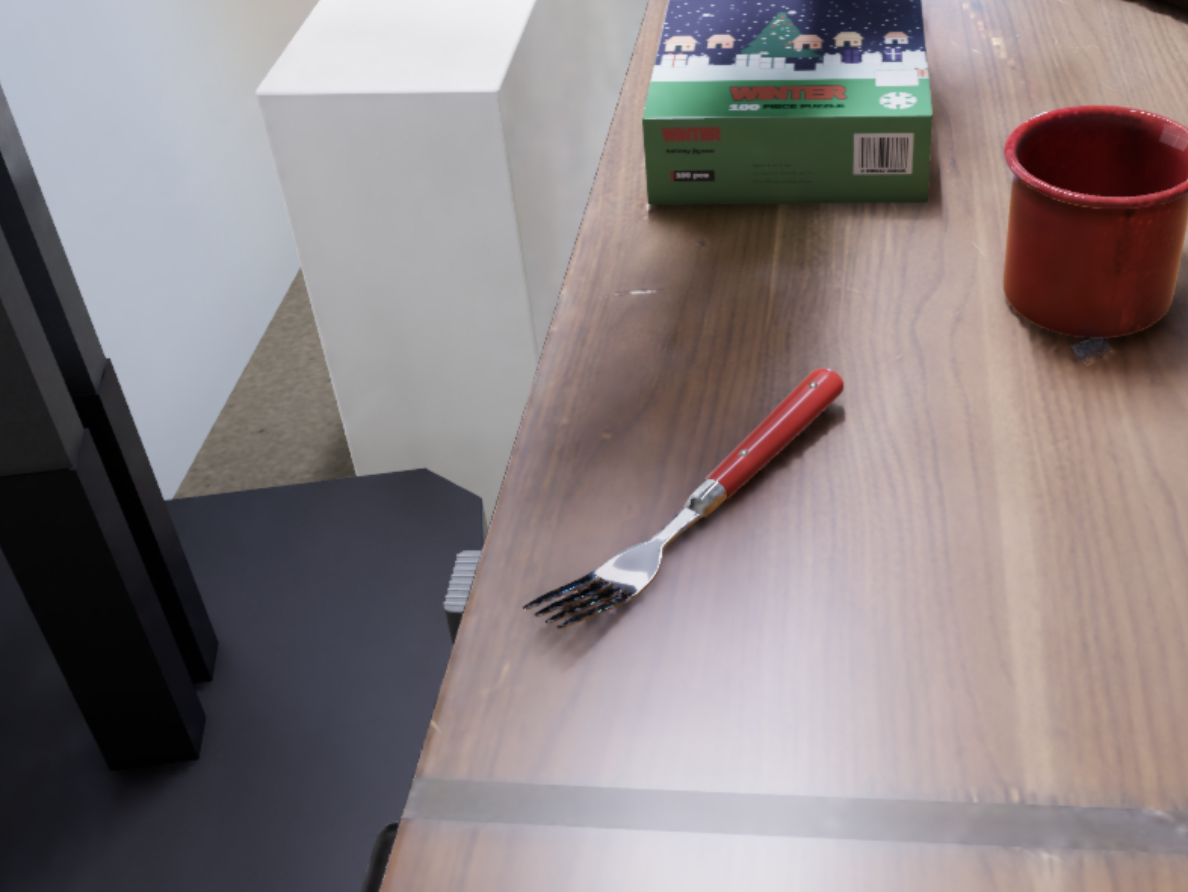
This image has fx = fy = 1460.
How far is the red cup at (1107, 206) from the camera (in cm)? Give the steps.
Real span: about 11.4 cm
Edges: (1107, 106), (1107, 337)
Apparent span = 337 - 106 = 231 px
Depth = focal length * real span / apparent span = 1460 * 11.4 / 231 = 72.1 cm
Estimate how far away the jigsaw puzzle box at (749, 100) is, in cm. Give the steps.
Real span: about 15.5 cm
Edges: (645, 102), (930, 98)
Apparent span = sqrt((930 - 645)^2 + (102 - 98)^2) = 285 px
Depth = focal length * real span / apparent span = 1460 * 15.5 / 285 = 79.4 cm
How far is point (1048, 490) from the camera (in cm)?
61.6
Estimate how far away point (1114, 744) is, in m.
0.513
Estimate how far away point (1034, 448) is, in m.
0.638
